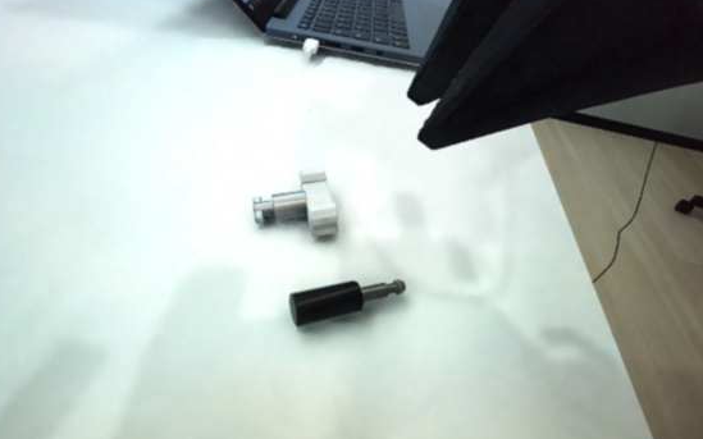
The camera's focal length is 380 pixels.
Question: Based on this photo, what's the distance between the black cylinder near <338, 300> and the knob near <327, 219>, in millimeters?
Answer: 41 mm

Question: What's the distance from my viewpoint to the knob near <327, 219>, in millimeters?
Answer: 168 mm

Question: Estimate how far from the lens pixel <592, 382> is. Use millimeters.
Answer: 145 mm

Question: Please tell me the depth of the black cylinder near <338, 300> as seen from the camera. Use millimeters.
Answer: 141 mm

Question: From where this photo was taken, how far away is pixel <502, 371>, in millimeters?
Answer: 143 mm

